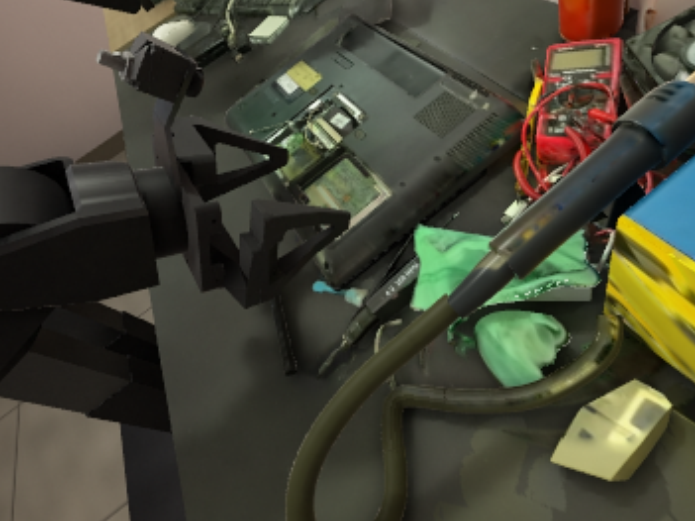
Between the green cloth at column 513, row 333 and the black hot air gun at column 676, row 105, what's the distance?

around 6.9 inches

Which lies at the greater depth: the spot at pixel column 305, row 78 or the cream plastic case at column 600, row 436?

the spot at pixel column 305, row 78

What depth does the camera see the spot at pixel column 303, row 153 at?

around 19.4 inches

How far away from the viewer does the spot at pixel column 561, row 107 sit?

around 13.8 inches

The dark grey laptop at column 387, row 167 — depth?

around 15.8 inches

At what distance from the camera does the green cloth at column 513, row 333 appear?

around 11.4 inches

